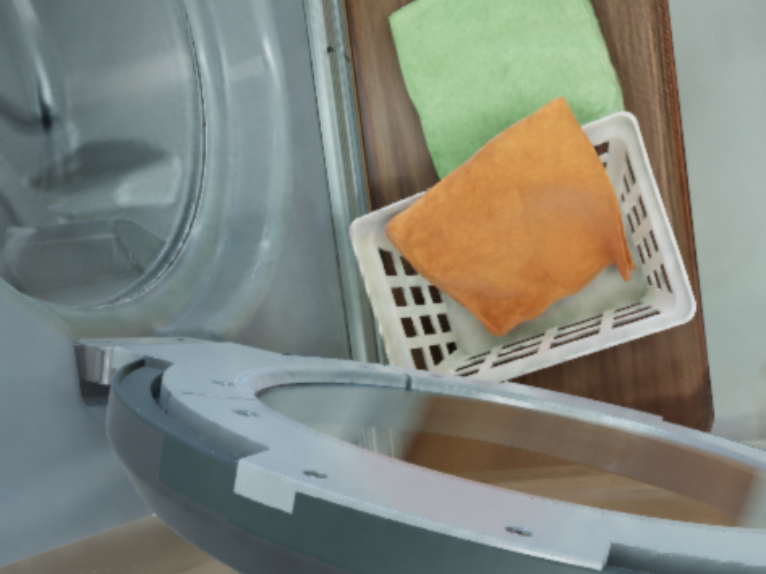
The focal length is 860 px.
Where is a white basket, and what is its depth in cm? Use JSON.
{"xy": [619, 291], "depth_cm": 45.6}
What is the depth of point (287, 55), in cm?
43.5
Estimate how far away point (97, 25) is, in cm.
42.5
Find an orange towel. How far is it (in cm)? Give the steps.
Pixel: (561, 193)
Edge pixels: (436, 286), (609, 178)
Span in pixels = sqrt((609 - 436)^2 + (286 - 178)^2) = 204 px
Physical span ≈ 10.1 cm
Distance from the camera = focal length * physical span / span in pixels = 860 * 10.1 / 204 = 42.6 cm
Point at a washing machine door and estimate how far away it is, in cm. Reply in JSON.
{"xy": [378, 462], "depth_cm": 18.1}
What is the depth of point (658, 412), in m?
0.457
